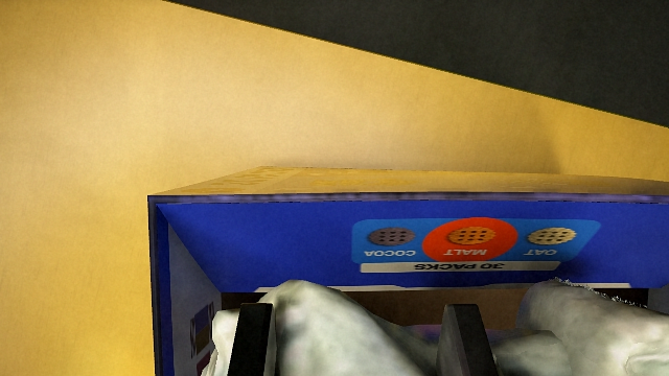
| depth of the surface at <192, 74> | 443 mm. |
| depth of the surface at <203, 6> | 1159 mm. |
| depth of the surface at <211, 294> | 280 mm. |
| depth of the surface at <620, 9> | 1154 mm. |
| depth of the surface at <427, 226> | 234 mm. |
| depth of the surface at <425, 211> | 224 mm. |
